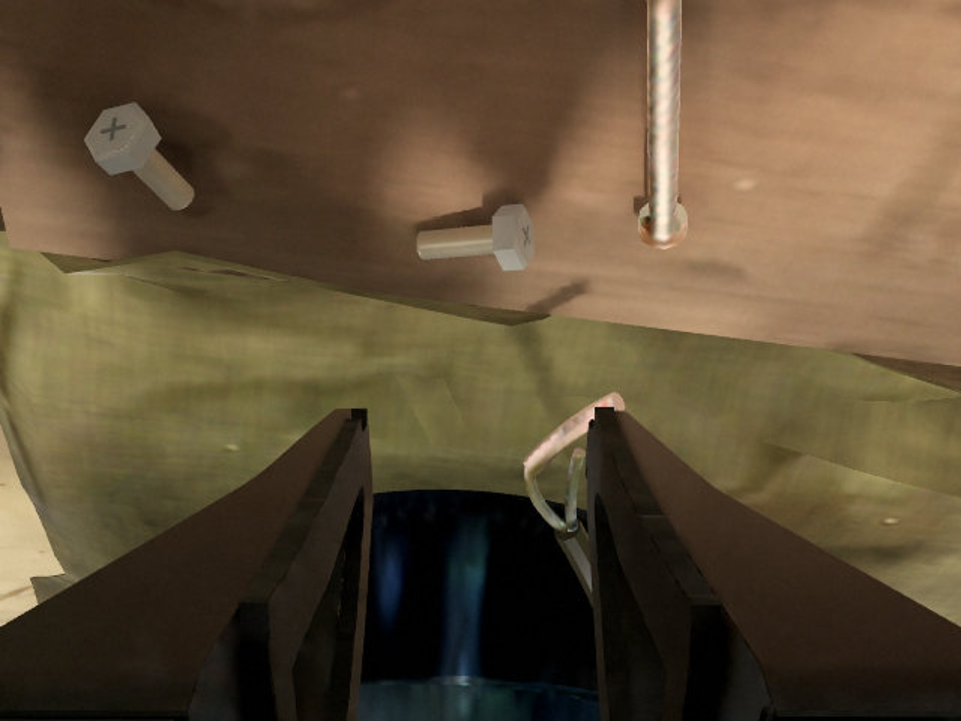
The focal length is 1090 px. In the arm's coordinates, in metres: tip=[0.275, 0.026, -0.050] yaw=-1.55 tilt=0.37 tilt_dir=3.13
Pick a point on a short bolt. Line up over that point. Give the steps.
Short bolt: pixel (496, 238)
Going straight down, the gripper lands at: (483, 207)
Offset right in the picture: about 0.003 m
Offset up in the picture: about 0.002 m
Picture right, in the arm's axes = (cos(yaw), sin(yaw)) = (cos(-1.55), sin(-1.55)) = (0.021, -1.000)
Picture up, in the arm's axes = (-sin(yaw), cos(yaw)) = (1.000, 0.021)
Move = offset right * picture right + offset up * picture up = 0.003 * (0.021, -1.000) + 0.002 * (1.000, 0.021) = (0.002, -0.003) m
New position = tip + move = (0.275, 0.026) + (0.002, -0.003) = (0.277, 0.023) m
Length of the move = sqrt(0.002^2 + (-0.003)^2) = 0.004 m
Lined up already (within 0.02 m)? 0.004 < 0.02, so yes
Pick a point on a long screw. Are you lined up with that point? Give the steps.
Long screw: pixel (656, 227)
Going straight down, the gripper lands at: (483, 207)
Offset right in the picture: about 0.029 m
Offset up in the picture: about 0.003 m
Picture right, in the arm's axes = (cos(yaw), sin(yaw)) = (cos(-1.55), sin(-1.55)) = (0.021, -1.000)
Picture up, in the arm's axes = (-sin(yaw), cos(yaw)) = (1.000, 0.021)
Move = offset right * picture right + offset up * picture up = 0.029 * (0.021, -1.000) + 0.003 * (1.000, 0.021) = (0.004, -0.029) m
New position = tip + move = (0.275, 0.026) + (0.004, -0.029) = (0.279, -0.003) m
Length of the move = sqrt(0.004^2 + (-0.029)^2) = 0.029 m
Lined up (within 0.02 m)? 0.029 >= 0.02, so no
